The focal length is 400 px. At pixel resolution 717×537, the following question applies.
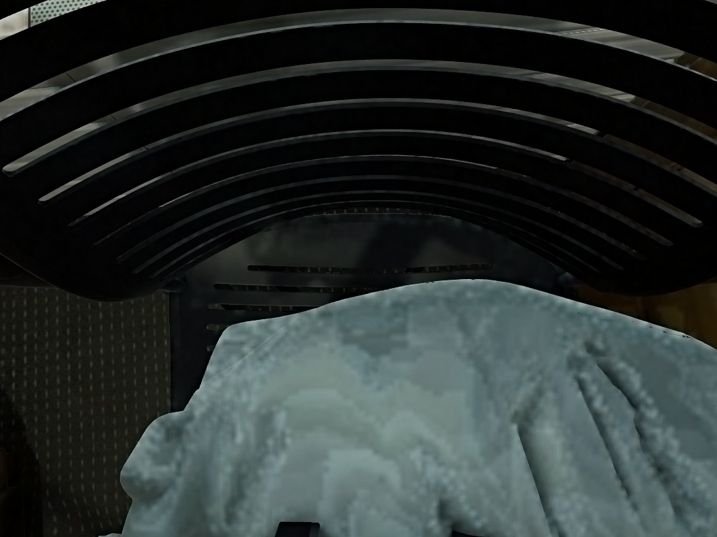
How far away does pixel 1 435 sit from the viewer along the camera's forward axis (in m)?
0.892

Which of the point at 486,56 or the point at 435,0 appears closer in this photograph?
the point at 435,0

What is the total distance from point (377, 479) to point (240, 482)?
0.076ft

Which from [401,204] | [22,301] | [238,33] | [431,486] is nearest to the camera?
[431,486]

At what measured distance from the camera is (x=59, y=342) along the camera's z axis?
3.056 ft

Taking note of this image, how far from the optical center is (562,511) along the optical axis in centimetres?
6.5

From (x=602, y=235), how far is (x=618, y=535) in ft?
0.958

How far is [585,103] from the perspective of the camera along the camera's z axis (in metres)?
0.224

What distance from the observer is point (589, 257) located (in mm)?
338

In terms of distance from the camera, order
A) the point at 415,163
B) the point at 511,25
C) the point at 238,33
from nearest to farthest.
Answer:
1. the point at 415,163
2. the point at 238,33
3. the point at 511,25

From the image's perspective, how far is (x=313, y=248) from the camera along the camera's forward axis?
1.662 ft

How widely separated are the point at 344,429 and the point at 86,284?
305 mm

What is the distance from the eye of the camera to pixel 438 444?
6.6 cm

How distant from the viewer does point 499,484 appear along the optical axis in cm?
6.3

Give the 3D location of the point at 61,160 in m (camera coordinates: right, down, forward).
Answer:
(-0.156, -0.056, 0.212)

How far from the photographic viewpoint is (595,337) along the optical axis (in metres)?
0.094

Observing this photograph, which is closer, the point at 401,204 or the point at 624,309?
the point at 401,204

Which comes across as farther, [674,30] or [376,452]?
[674,30]

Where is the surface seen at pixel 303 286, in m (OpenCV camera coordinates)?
(-0.070, 0.023, 0.511)

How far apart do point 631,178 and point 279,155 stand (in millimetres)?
223

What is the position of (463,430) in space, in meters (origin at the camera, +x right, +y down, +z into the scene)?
(0.018, 0.028, 0.068)

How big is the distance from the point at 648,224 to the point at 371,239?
295 millimetres

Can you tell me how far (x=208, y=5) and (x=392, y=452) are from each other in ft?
0.647
